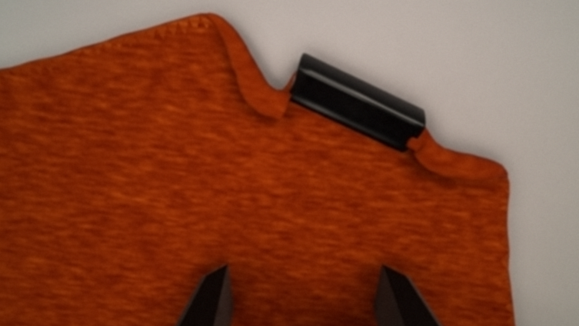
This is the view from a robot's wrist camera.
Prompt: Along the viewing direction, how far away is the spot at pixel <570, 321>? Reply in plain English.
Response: Estimated at 0.14 metres.

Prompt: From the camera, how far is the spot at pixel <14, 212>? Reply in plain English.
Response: It's about 0.13 metres away.

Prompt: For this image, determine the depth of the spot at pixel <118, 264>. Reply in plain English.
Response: 0.13 metres.

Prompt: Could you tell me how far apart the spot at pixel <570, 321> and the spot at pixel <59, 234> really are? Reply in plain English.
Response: That's roughly 0.21 metres.

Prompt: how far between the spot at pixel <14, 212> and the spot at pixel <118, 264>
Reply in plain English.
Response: Estimated: 0.04 metres.

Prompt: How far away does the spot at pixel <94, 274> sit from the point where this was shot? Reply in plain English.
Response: The camera is 0.13 metres from the spot at pixel <94, 274>.

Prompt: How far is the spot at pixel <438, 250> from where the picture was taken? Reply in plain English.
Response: The spot at pixel <438, 250> sits about 0.13 metres away.

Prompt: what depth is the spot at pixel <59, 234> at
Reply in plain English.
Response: I'd estimate 0.13 metres.

